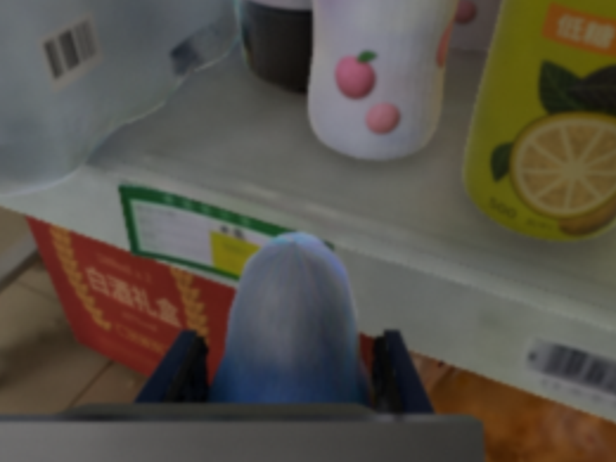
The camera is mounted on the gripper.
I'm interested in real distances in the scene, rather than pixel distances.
how far between the spot at pixel (27, 261) and the spot at pixel (325, 143)
Answer:
about 46.5 centimetres
Estimate depth: the spot at pixel (24, 266).
Answer:
about 59.8 centimetres
camera to the spot at pixel (325, 143) distance pls
Answer:
about 25.5 centimetres
What's the depth to the spot at pixel (254, 22)?
Answer:
about 27.9 centimetres
what depth is the spot at pixel (403, 302) at
Answer:
about 21.7 centimetres
I want the depth gap: how far behind the spot at pixel (463, 114) is the spot at pixel (27, 261)?
Answer:
about 31.3 centimetres
Distance from the spot at pixel (74, 72) to the spot at pixel (463, 114)?
Answer:
about 18.1 centimetres
Tell me the distance from the camera to the spot at pixel (74, 72).
Answer:
about 21.6 centimetres
